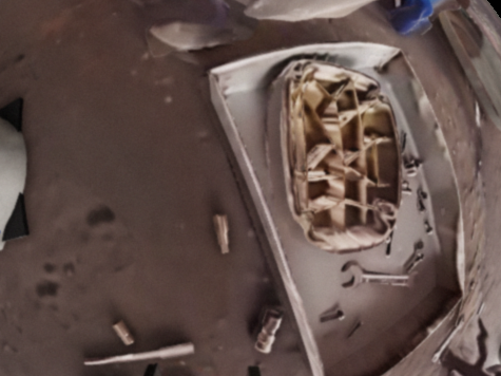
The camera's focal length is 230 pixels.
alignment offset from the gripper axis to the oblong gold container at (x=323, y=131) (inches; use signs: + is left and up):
-4.0, 6.1
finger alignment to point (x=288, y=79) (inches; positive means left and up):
-2.6, 7.7
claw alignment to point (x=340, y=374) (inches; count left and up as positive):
-6.0, -4.3
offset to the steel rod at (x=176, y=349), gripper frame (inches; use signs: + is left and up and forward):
1.3, -2.1, 3.3
